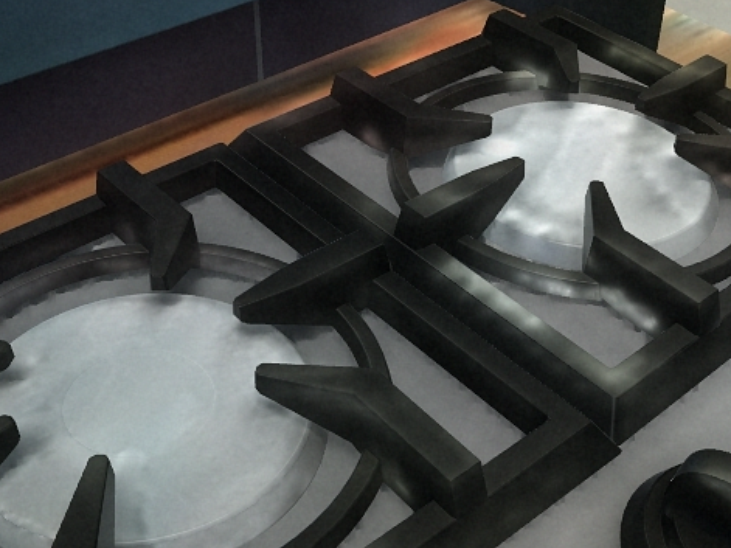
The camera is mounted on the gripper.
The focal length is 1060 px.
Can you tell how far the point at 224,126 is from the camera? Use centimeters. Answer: 35.1 cm.
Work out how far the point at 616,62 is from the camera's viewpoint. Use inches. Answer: 13.7 in.
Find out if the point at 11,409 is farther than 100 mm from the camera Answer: Yes.
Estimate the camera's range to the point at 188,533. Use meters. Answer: 0.201 m.
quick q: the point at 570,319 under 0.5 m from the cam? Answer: Yes.
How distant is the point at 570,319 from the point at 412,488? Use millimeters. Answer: 71 mm.
